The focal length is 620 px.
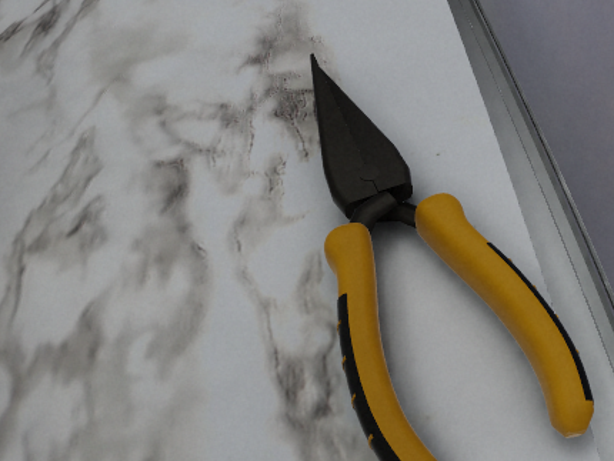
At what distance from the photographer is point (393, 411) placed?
0.477 feet

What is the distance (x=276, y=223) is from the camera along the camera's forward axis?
0.680 feet

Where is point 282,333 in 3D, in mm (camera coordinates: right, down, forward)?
(-8, 30, 183)

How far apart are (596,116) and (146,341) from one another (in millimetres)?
158

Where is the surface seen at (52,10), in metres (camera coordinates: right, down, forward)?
(-0.153, -0.122, 0.326)

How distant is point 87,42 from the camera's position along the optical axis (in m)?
0.296

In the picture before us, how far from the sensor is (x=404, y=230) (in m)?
0.197

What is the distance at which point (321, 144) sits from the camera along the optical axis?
0.675 feet

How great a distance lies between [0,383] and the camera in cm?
18.8

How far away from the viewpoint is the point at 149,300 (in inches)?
7.78

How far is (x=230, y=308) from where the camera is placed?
191 millimetres

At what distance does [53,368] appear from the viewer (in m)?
0.188

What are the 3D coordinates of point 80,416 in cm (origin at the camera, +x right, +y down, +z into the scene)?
(-7.1, 5.6, 17.7)
